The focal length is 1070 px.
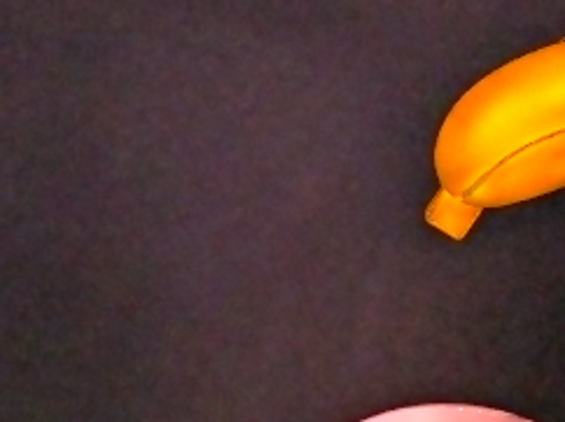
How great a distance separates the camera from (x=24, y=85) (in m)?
0.29

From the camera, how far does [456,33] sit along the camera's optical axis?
0.919 feet

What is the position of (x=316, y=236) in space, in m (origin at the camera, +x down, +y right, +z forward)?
(0.007, 0.009, 0.277)

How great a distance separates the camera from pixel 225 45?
28.8cm

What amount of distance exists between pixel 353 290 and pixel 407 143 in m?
0.04

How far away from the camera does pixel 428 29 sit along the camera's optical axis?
28.1 cm

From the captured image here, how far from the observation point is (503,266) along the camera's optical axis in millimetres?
269

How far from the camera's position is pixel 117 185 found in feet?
0.94

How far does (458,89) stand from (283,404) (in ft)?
0.30

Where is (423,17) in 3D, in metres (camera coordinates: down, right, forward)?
(-0.050, 0.037, 0.282)

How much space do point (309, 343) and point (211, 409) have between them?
3.1 cm

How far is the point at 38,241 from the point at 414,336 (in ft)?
0.34

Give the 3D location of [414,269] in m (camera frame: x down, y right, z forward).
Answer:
(0.015, 0.034, 0.272)

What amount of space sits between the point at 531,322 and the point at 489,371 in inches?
0.64

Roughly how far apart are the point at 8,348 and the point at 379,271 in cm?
10.1

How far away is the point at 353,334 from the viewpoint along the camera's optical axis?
272 millimetres

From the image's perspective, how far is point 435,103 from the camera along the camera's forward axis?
0.912ft

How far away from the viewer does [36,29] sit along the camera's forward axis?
0.30 meters
